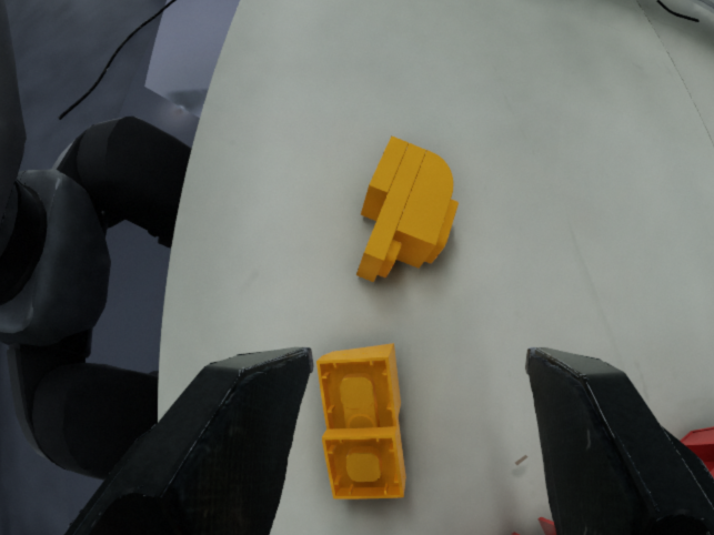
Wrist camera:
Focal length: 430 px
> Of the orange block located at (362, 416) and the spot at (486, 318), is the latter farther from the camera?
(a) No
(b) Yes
(b)
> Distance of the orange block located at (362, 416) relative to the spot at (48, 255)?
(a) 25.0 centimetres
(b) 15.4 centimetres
(a)
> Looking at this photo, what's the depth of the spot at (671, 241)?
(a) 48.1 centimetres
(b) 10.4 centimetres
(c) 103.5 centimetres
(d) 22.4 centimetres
(d)
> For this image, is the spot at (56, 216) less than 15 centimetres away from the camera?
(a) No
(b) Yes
(a)
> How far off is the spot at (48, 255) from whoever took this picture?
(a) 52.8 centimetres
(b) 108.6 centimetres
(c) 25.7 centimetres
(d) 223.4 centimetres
(c)
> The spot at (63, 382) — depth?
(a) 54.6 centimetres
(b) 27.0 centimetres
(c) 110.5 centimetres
(b)
